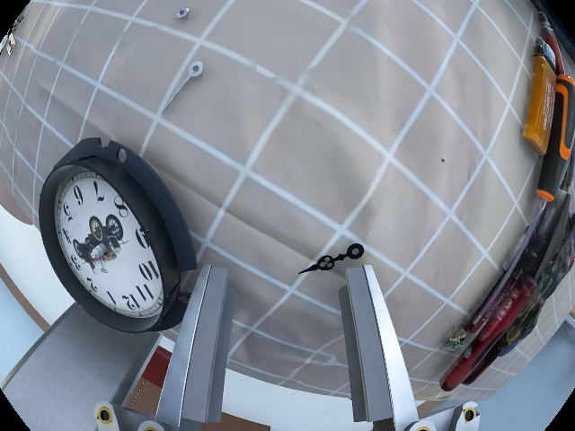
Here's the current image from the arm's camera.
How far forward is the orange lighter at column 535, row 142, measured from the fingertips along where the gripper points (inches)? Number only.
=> 1.2
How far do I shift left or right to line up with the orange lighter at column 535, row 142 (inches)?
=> 6.2 right
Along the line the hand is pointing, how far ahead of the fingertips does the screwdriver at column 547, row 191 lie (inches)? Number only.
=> 0.5
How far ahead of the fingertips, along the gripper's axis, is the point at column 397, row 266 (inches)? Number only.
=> 0.5
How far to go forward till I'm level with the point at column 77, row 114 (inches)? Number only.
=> 2.0
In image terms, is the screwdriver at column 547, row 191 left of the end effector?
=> No
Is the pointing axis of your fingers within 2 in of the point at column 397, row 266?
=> No
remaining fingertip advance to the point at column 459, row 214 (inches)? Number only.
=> 0.9
